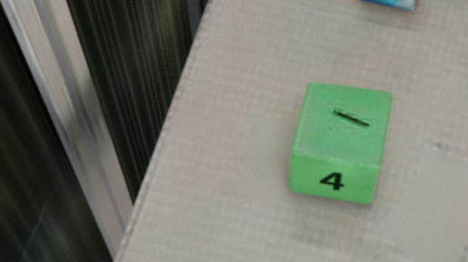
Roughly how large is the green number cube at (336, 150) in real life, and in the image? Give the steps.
Real span ≈ 9.7 cm
Endpoints: (328, 197), (348, 86)
Apparent span = √((348 − 328)² + (197 − 86)²) = 113 px
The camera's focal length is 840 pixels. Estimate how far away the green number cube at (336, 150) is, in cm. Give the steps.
Depth = focal length × real span ÷ apparent span = 840 × 9.7 ÷ 113 = 72.1 cm
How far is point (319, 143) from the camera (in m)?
0.68
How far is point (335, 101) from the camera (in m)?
0.70
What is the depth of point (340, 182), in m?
0.70
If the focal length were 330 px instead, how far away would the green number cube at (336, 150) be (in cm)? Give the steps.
Depth = focal length × real span ÷ apparent span = 330 × 9.7 ÷ 113 = 28.3 cm
